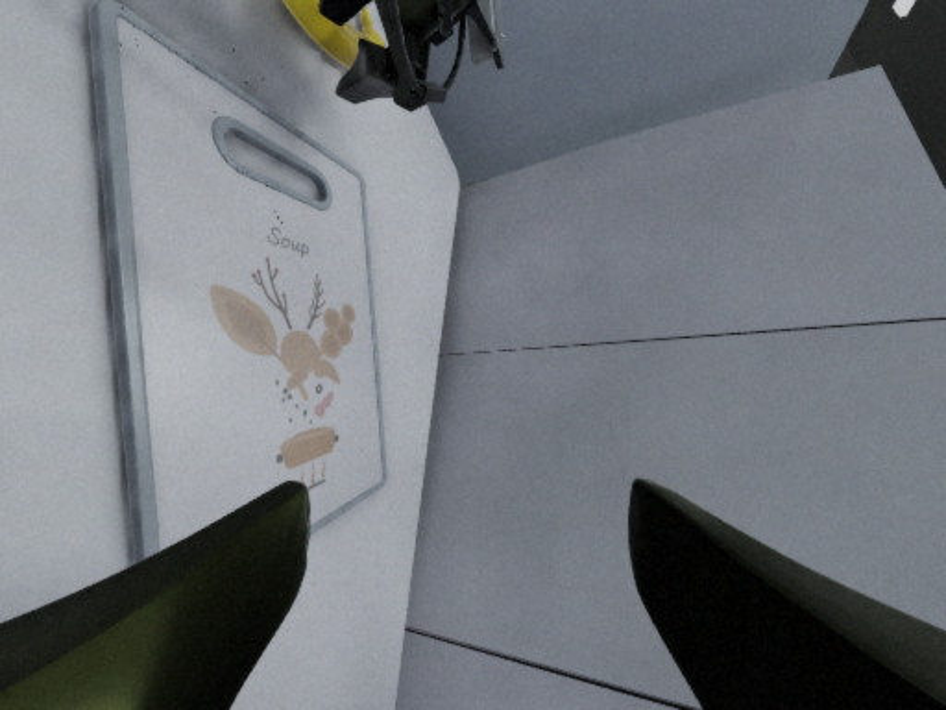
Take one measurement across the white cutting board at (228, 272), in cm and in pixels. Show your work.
Real span: about 22.2 cm
Edge pixels: (111, 282), (371, 261)
Apparent span = sqrt((371 - 111)^2 + (282 - 261)^2) = 261 px
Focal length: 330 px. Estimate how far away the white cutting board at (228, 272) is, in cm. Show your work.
Depth = focal length * real span / apparent span = 330 * 22.2 / 261 = 28.1 cm
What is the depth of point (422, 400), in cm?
50.3
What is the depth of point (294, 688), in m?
0.28
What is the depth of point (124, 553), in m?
0.19
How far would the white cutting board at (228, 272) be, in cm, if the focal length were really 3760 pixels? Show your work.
Depth = focal length * real span / apparent span = 3760 * 22.2 / 261 = 319.8 cm
